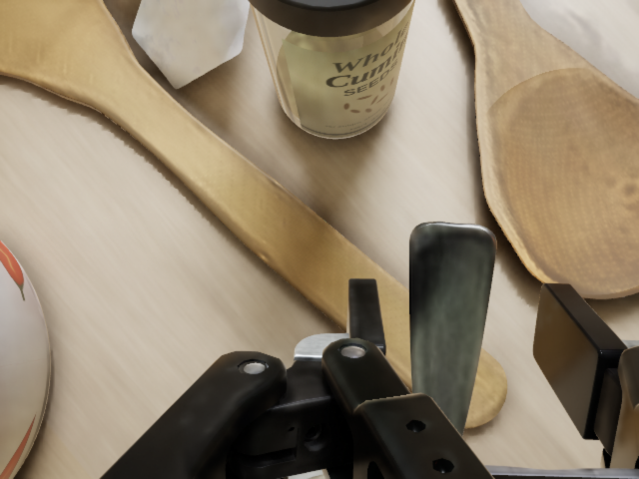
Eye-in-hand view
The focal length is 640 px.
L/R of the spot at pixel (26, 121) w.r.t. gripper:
left
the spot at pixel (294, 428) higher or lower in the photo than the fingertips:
lower
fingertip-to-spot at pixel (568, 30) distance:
14.1 centimetres
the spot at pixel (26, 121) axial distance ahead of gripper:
9.4 centimetres
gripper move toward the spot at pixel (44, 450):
left 13.7 centimetres, down 7.7 centimetres and forward 4.0 centimetres
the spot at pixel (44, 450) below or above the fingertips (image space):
below
